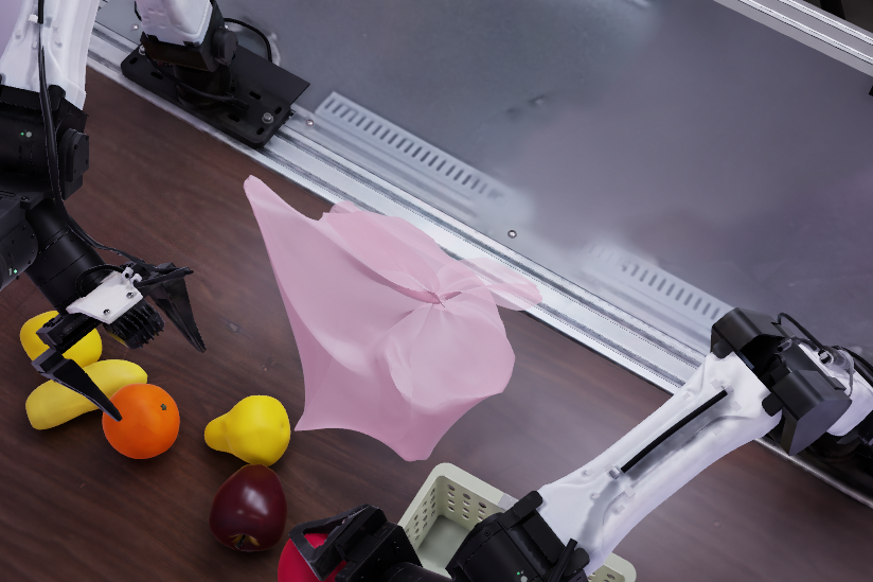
What's the distance to the pink crumpled sheet near (378, 285) from the camera position? Roughly is fine. -> about 122 cm
Estimate the dark red apple near (242, 514)'s real width, not how big it looks in the image. Roughly is fine. -> about 7 cm
Test: the yellow pear width greater than 3 cm? -> yep
